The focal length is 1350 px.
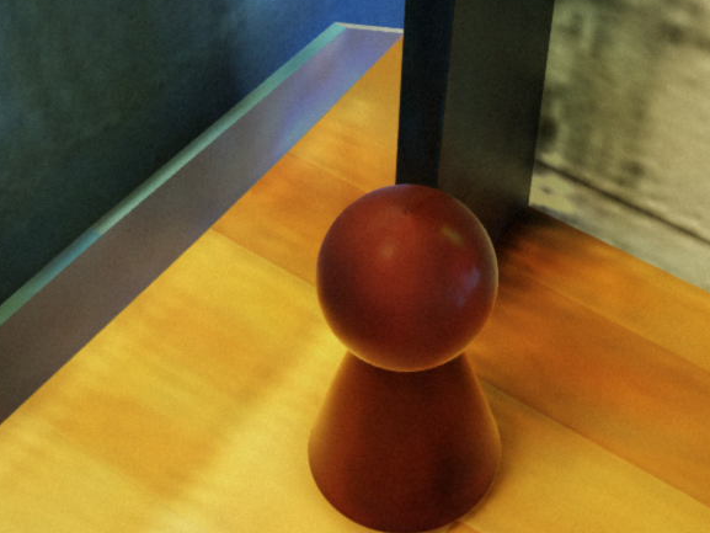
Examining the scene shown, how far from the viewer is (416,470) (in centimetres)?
25.0

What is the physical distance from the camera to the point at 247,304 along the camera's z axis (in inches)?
11.73

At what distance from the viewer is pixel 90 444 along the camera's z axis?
27.6 cm

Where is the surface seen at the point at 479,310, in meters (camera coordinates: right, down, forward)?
(0.020, 0.007, 0.221)

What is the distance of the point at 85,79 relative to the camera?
0.360m

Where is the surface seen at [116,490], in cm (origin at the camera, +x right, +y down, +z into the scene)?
(-4.7, 4.4, 26.9)

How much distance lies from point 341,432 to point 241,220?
0.254ft

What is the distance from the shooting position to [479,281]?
0.219 m

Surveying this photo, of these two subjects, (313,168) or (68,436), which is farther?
(313,168)

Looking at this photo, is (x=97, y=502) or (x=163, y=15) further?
(x=163, y=15)

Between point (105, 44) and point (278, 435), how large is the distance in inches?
5.29

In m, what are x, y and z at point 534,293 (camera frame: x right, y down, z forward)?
(0.040, 0.006, 0.298)

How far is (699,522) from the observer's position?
261 millimetres

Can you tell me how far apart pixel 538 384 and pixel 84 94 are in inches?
6.01

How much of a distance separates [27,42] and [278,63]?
0.370 ft

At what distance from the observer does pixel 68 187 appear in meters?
0.374

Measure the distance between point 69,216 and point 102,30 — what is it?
0.054 meters

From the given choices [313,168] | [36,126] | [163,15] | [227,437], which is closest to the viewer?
[227,437]

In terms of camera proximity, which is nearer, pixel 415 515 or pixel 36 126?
pixel 415 515

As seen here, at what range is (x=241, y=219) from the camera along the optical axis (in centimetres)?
31.4

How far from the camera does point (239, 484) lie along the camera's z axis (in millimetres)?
269

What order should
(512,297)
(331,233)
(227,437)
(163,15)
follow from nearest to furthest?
(331,233)
(227,437)
(512,297)
(163,15)
